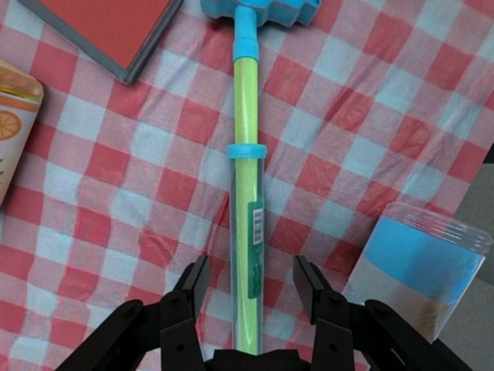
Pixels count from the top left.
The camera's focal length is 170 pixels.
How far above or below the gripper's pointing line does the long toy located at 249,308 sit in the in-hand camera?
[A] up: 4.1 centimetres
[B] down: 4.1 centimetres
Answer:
B
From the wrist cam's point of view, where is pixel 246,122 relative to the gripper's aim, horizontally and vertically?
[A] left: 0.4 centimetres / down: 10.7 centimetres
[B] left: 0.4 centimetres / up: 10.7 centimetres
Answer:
B
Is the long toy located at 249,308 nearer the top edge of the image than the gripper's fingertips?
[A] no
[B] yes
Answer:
A
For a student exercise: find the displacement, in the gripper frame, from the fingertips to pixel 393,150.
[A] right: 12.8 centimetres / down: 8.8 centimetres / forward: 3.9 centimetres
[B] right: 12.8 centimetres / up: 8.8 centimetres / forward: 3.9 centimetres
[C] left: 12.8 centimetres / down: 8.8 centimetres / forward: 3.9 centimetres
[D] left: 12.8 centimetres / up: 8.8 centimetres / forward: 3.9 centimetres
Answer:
B
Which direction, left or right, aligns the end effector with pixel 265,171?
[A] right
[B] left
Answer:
A
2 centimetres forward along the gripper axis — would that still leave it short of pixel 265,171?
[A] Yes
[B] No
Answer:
A
